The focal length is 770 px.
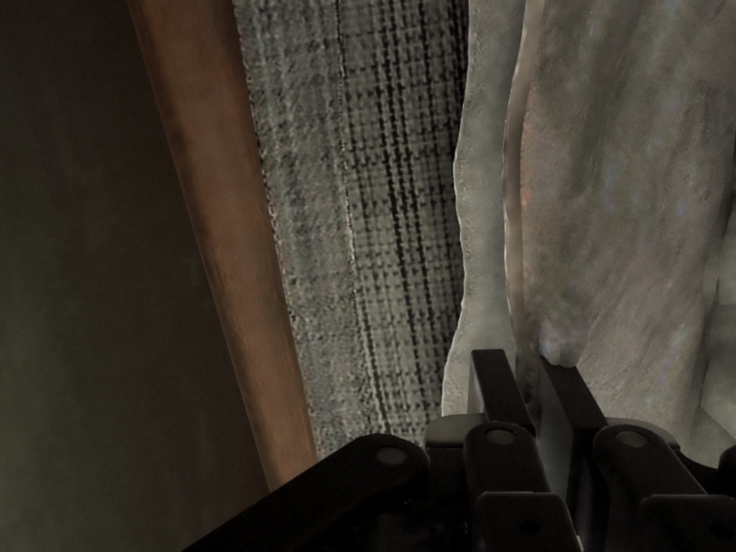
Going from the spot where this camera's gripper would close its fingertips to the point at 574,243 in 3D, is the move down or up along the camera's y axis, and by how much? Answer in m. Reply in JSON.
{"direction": "up", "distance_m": 0.032}

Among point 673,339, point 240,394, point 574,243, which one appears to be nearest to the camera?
point 574,243

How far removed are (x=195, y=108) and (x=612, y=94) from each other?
0.110 m

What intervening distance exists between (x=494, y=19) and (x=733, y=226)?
0.080m

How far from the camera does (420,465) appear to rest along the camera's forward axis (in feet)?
0.382

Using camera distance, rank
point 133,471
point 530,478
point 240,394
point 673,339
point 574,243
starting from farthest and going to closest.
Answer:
point 240,394, point 133,471, point 673,339, point 574,243, point 530,478

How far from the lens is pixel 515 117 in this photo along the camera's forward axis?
0.155m

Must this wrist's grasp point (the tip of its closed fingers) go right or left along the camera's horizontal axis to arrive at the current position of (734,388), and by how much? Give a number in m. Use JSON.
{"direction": "right", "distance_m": 0.063}

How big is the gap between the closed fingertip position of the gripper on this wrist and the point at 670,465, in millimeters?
55

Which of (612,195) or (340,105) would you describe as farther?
(340,105)

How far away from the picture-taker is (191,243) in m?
0.421

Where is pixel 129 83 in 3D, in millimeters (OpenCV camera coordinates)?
(-116, -94, 376)

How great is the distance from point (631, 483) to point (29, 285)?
0.749 ft

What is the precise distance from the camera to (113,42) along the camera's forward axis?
36.6 centimetres

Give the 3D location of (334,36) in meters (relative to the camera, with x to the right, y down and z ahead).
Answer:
(-0.009, -0.062, 0.200)

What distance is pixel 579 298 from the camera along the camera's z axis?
16.8cm

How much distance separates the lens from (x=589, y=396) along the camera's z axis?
0.476 ft

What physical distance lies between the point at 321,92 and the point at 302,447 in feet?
0.362

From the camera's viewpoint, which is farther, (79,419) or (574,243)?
(79,419)

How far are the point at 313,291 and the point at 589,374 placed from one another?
3.19 inches

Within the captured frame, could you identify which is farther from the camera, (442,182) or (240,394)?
(240,394)

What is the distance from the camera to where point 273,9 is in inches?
7.79

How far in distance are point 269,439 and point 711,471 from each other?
0.149 meters

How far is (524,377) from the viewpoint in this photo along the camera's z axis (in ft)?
0.546

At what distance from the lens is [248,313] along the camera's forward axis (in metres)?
0.231

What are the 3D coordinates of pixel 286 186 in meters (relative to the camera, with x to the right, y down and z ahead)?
(-0.023, -0.025, 0.213)

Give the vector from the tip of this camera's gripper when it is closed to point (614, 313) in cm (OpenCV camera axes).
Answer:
(2.4, -1.7, 0.8)
